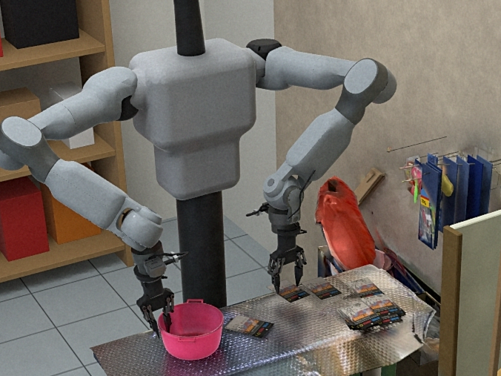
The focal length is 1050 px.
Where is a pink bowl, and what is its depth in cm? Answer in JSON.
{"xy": [213, 320], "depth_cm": 271.0}
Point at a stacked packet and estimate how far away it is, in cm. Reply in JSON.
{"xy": [365, 317], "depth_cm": 274.1}
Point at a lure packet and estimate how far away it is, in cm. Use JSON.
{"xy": [430, 196], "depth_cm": 275.5}
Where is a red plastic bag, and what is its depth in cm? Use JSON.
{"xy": [336, 222], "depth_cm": 334.7}
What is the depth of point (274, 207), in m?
2.71
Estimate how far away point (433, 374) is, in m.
3.01
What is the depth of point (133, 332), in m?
4.13
